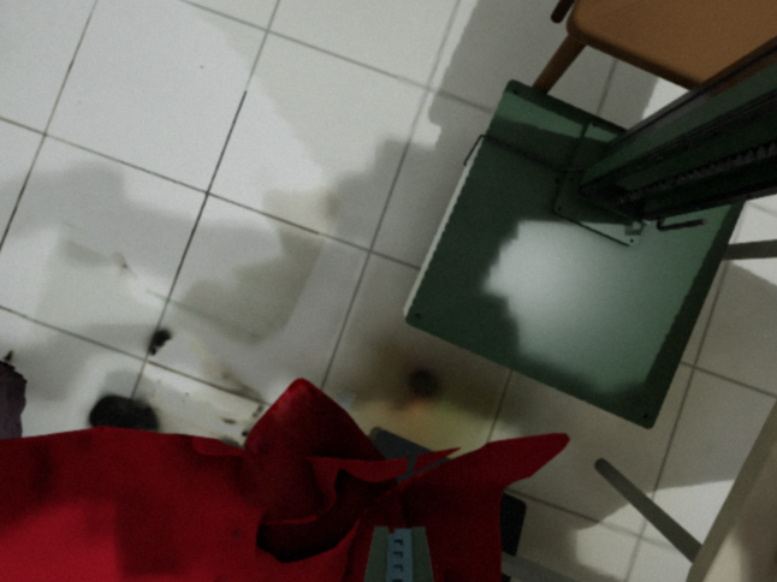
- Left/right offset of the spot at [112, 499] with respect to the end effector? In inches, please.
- Roughly 6 in to the left.
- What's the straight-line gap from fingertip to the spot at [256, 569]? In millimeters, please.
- The fingertips are 114 mm from the spot at [256, 569].
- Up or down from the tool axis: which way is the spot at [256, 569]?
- For pointing at the spot at [256, 569], the required vertical shift in the gripper's own frame is down.
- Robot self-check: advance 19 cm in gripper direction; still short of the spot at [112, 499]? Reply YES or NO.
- NO
